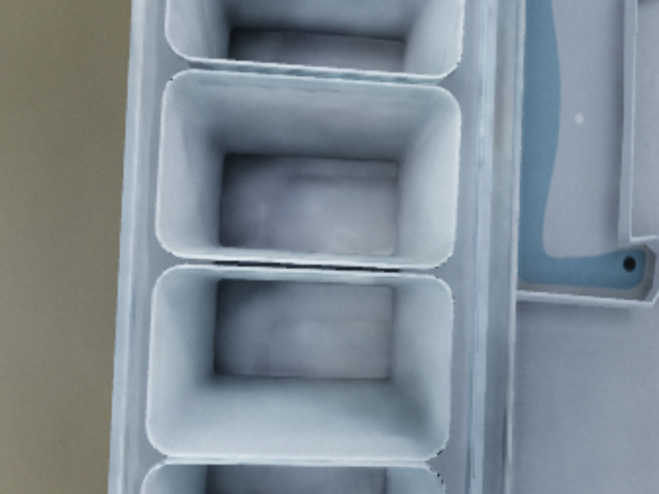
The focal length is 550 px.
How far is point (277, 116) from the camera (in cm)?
20.1
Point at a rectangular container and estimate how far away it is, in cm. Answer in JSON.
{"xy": [224, 146], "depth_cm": 24.3}
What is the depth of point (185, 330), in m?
0.198
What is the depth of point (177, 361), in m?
0.189
